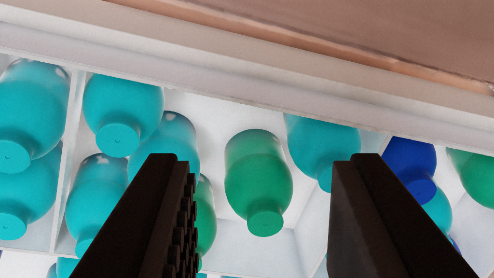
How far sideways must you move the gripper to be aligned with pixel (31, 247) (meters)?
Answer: Left: 0.082 meters.
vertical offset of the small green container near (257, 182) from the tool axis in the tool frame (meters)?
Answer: Down: 0.036 meters.
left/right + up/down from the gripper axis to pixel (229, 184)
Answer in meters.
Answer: Left: 0.009 meters, down: 0.039 meters.
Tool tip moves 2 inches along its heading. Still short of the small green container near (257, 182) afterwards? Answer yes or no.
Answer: Yes.
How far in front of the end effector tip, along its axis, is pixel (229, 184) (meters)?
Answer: 0.095 meters.
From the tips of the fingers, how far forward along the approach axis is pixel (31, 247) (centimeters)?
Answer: 9.0 centimeters.
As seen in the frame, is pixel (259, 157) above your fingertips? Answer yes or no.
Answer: Yes.
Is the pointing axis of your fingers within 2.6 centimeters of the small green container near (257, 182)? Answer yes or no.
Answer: No.
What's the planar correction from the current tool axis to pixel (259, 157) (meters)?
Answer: Right: 0.002 meters, down: 0.030 meters.
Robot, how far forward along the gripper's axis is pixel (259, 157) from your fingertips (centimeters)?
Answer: 9.9 centimeters.
